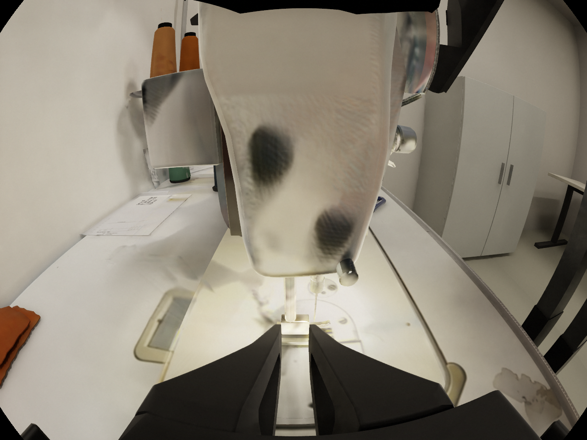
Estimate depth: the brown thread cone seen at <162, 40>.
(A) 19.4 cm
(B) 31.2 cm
B
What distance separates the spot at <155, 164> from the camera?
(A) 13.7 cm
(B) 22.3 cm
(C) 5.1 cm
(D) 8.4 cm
D
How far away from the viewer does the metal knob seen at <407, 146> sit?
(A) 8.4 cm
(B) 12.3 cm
B
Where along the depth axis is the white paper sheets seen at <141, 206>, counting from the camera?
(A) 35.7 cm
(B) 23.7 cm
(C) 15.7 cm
A
